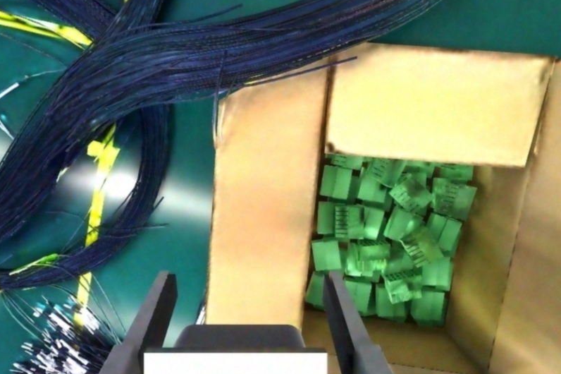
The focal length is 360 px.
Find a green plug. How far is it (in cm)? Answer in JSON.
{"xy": [408, 286], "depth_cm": 28.3}
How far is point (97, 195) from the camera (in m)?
0.33
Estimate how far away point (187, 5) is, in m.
0.30
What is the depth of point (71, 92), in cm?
25.4
